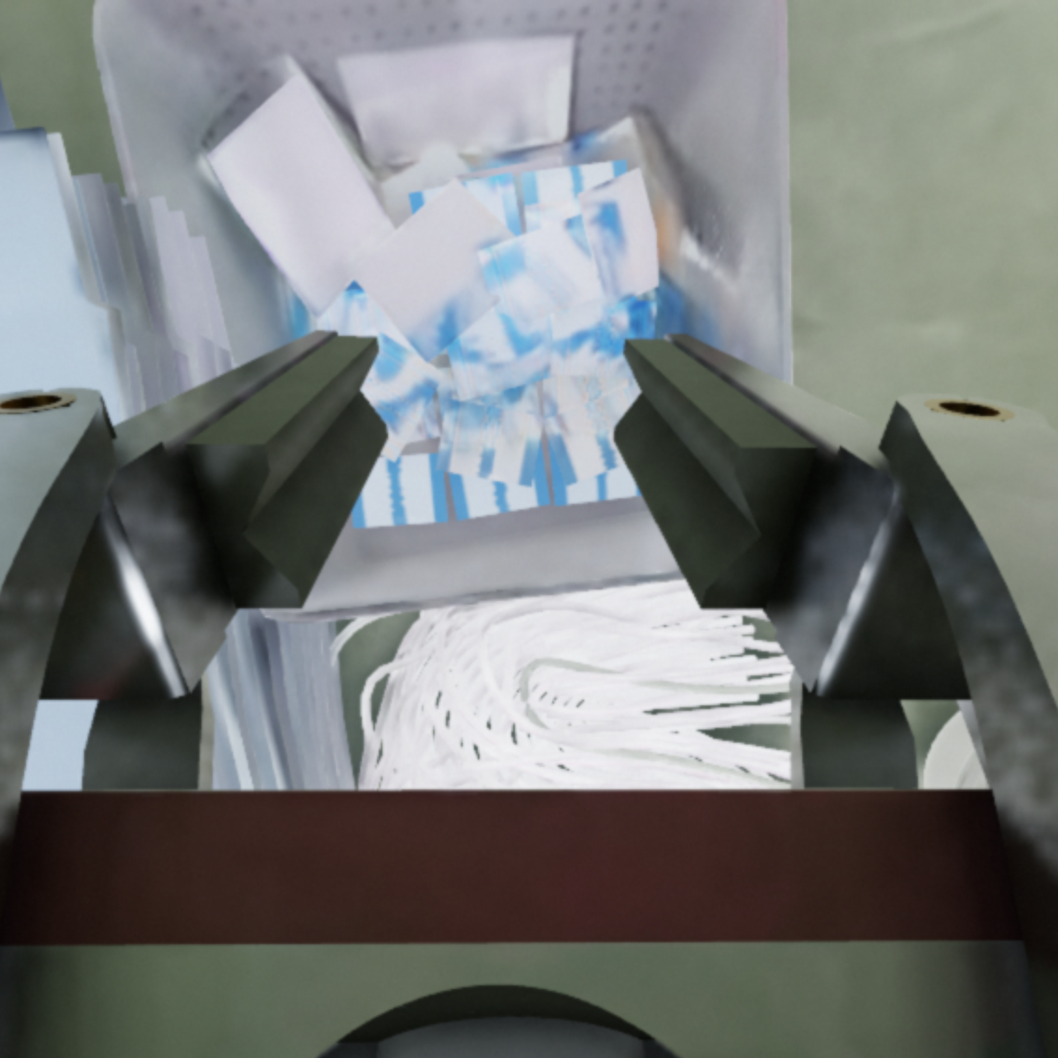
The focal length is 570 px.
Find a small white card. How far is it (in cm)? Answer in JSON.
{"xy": [282, 139], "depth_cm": 14.0}
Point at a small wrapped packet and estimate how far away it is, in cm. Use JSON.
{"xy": [598, 329], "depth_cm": 16.8}
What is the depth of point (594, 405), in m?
0.18
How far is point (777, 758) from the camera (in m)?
0.20
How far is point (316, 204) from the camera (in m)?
0.15
